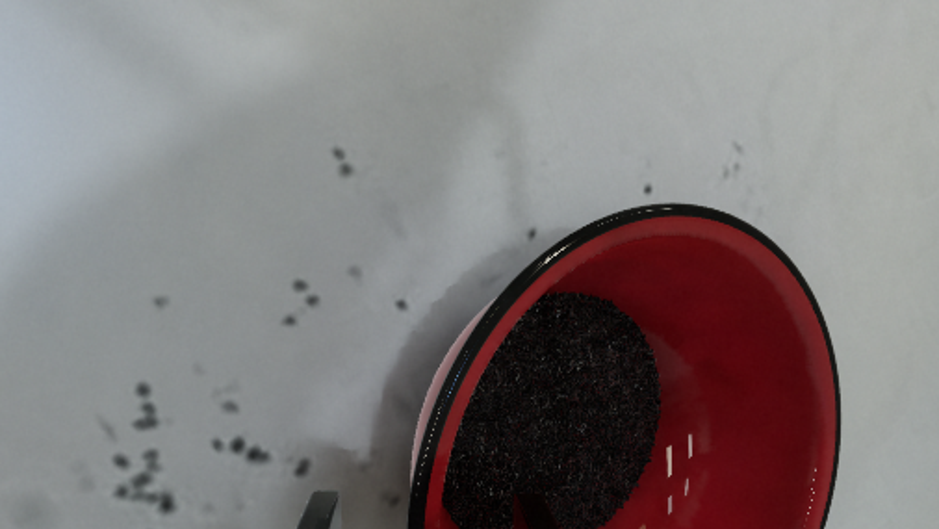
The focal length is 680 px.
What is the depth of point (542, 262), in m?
0.162
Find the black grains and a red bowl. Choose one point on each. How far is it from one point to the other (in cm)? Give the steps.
Black grains: at (591, 424), depth ≈ 23.9 cm
Red bowl: at (767, 381), depth ≈ 23.0 cm
Difference in the image plane ≈ 6.0 cm
Depth difference = 23.9 − 23.0 = 0.9 cm
Distance = √(difference in the image plane² + depth difference²) = √(6.0² + 0.9²) = 6.1 cm
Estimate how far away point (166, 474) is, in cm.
18.7
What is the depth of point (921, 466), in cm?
35.8
